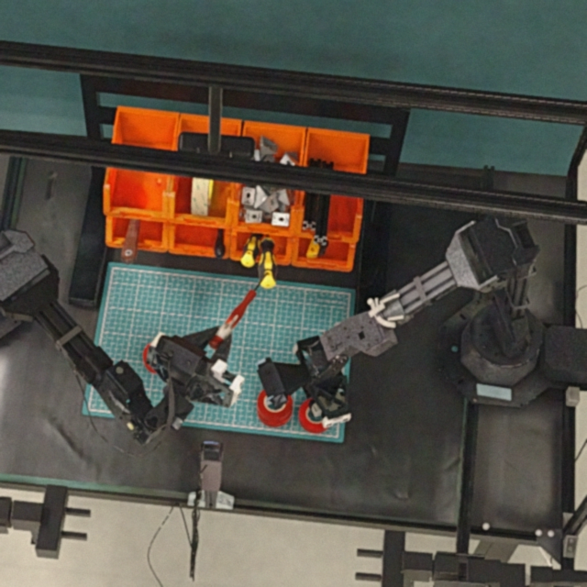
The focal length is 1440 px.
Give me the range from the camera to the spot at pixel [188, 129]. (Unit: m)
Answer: 2.41 m
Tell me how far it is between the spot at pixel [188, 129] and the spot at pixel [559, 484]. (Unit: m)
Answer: 0.87 m
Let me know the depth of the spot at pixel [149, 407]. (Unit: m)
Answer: 2.10 m
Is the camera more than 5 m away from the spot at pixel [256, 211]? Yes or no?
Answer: No
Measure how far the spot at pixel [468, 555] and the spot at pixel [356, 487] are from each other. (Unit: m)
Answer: 0.37 m
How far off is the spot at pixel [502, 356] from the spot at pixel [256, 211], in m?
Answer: 0.49 m
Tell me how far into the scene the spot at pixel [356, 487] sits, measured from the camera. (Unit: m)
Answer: 2.43 m
